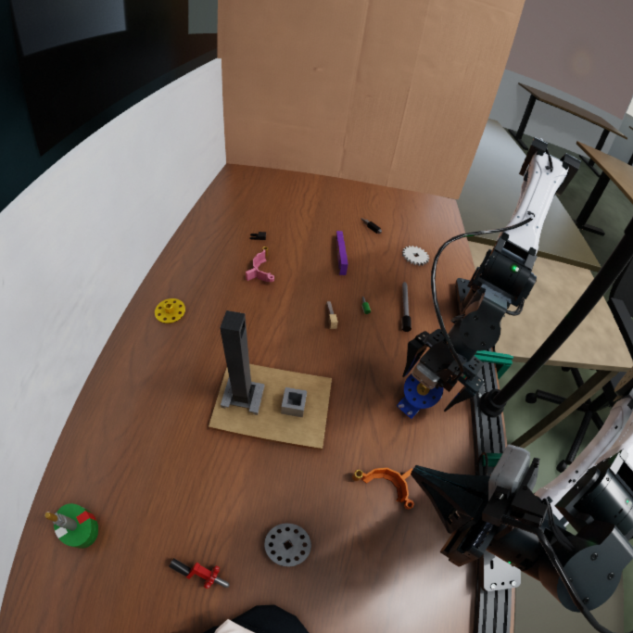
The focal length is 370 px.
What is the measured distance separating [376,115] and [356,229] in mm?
369

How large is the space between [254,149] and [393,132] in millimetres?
460

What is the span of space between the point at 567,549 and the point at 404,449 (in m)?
0.417

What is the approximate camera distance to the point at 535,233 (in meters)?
0.476

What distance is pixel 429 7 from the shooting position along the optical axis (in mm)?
702

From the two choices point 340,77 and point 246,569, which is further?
point 340,77

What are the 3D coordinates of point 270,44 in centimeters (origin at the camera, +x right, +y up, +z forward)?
(-13.7, 77.1, 85.0)

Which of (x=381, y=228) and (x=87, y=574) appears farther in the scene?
(x=381, y=228)

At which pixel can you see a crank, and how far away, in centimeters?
[189, 574], 42.5 centimeters

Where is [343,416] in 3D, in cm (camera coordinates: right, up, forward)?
(4.8, -17.9, 64.5)

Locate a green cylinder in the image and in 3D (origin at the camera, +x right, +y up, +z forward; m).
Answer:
(67, 529), at (-0.391, -0.338, 0.421)

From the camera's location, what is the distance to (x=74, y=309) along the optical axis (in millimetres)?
563

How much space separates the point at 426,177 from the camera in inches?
44.60

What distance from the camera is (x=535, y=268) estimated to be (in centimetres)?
104.6

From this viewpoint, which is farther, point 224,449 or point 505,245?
point 224,449

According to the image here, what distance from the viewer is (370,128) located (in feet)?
3.361

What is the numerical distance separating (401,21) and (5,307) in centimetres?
108.4

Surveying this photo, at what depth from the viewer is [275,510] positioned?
1.727 feet

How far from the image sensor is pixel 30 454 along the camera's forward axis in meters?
0.459

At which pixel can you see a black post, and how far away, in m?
(234, 343), 0.486 m
